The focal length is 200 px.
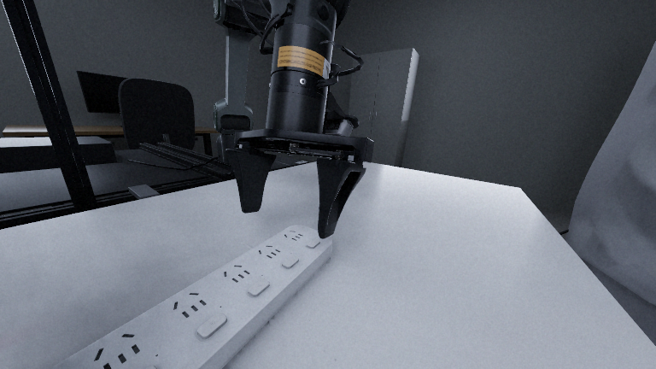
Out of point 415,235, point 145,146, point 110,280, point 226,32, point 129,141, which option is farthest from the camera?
point 129,141

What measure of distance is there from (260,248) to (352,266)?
0.114m

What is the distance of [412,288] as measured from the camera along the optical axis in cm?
22.7

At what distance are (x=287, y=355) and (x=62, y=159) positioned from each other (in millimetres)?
541

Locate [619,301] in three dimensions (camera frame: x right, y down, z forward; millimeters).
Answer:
(1310, 524, 909)

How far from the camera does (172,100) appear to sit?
4.950 ft

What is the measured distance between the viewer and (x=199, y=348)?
0.432 ft

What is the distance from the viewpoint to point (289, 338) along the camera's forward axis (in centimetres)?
16.7

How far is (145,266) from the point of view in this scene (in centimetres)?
23.5

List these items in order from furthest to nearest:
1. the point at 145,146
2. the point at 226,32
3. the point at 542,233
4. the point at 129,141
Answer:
the point at 129,141
the point at 145,146
the point at 226,32
the point at 542,233

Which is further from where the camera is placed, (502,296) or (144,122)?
(144,122)

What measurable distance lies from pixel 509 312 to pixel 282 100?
30.4 centimetres

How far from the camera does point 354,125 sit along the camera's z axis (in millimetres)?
263

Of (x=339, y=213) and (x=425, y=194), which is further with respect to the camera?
(x=425, y=194)

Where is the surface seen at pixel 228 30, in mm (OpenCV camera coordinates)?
(-194, -300, 394)

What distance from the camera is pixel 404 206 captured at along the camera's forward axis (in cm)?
45.3

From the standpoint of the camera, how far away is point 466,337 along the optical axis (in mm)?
177

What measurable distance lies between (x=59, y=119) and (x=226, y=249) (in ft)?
1.365

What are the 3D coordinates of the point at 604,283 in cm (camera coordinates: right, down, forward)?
(139.1, 49.7, 101.8)

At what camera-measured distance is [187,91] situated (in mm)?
1581

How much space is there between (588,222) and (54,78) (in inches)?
88.02

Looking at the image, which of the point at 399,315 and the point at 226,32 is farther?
the point at 226,32

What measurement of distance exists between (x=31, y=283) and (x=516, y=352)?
1.504 ft
